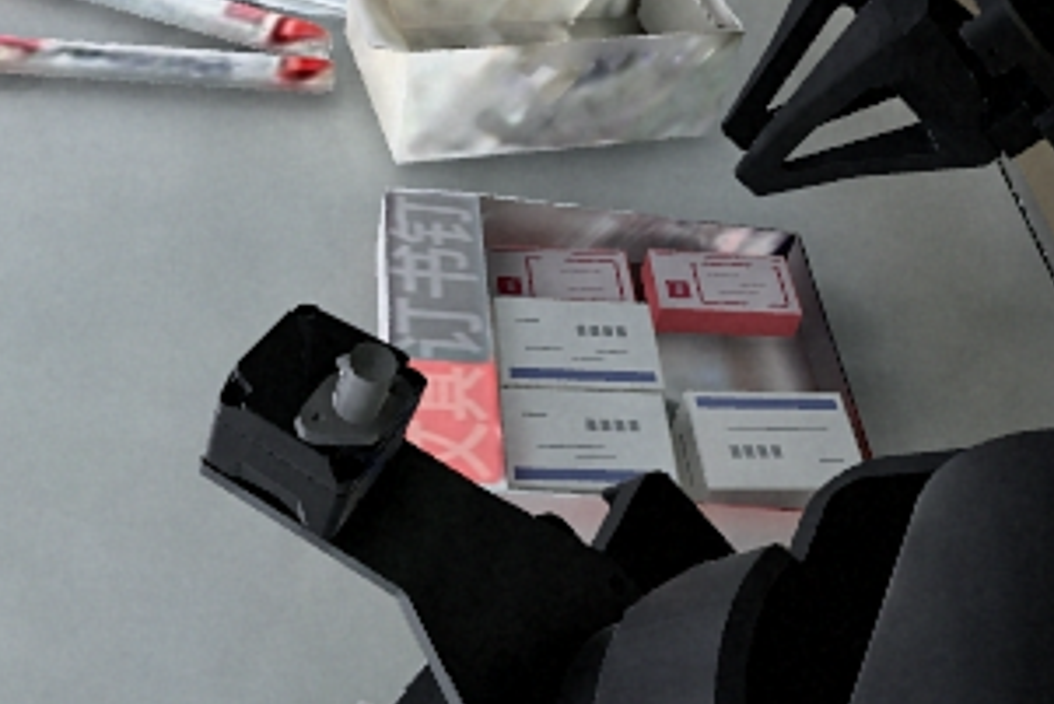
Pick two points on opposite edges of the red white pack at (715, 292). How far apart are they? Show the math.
Actual span ≈ 5.6 cm
Edges: (645, 289), (798, 297)
Span in pixels = √((798 - 645)² + (297 - 289)²) = 153 px
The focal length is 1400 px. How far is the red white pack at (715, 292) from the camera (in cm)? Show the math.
Depth = focal length · actual span / span in pixels = 1400 · 5.6 / 153 = 51.2 cm
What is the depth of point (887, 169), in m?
0.450
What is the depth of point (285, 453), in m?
0.212
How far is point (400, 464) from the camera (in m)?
0.236
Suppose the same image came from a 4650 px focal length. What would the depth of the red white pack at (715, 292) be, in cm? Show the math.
Depth = focal length · actual span / span in pixels = 4650 · 5.6 / 153 = 170.2 cm
